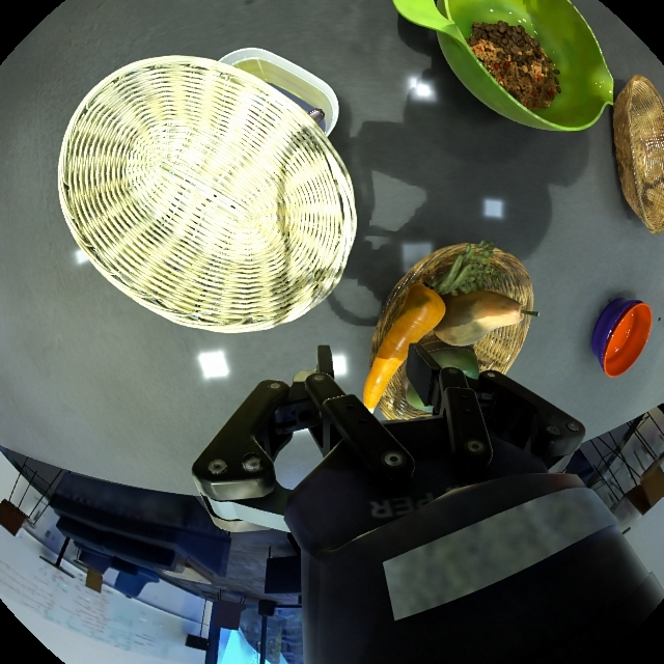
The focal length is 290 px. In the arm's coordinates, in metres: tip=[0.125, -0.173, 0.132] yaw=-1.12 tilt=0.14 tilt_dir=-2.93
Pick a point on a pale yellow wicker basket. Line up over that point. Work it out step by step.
Pale yellow wicker basket: at (227, 162)
Where the gripper would land: (346, 278)
Gap right in the image ≈ -0.098 m
Gap up in the image ≈ 0.117 m
Image right, in the arm's axes = (cos(yaw), sin(yaw)) = (cos(-1.12), sin(-1.12)) = (0.436, -0.900)
Image up, in the arm's axes = (-sin(yaw), cos(yaw)) = (0.900, 0.436)
Move = gap right · image right + gap up · image up = -0.098 · (0.436, -0.900) + 0.117 · (0.900, 0.436) = (0.063, 0.139) m
Goal = tip + move = (0.125, -0.173) + (0.063, 0.139) = (0.188, -0.034) m
Length of the move = √(0.063² + 0.139²) = 0.153 m
Lined up to begin with (within 0.02 m)? 0.153 ≥ 0.02, so no
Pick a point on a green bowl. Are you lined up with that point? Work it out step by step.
Green bowl: at (465, 64)
Where the gripper would land: (346, 278)
Gap right in the image ≈ 0.083 m
Gap up in the image ≈ 0.214 m
Image right, in the arm's axes = (cos(yaw), sin(yaw)) = (cos(-1.12), sin(-1.12)) = (0.436, -0.900)
Image up, in the arm's axes = (-sin(yaw), cos(yaw)) = (0.900, 0.436)
Move = gap right · image right + gap up · image up = 0.083 · (0.436, -0.900) + 0.214 · (0.900, 0.436) = (0.229, 0.019) m
Goal = tip + move = (0.125, -0.173) + (0.229, 0.019) = (0.354, -0.154) m
Length of the move = √(0.229² + 0.019²) = 0.230 m
Lined up (within 0.02 m)? 0.230 ≥ 0.02, so no
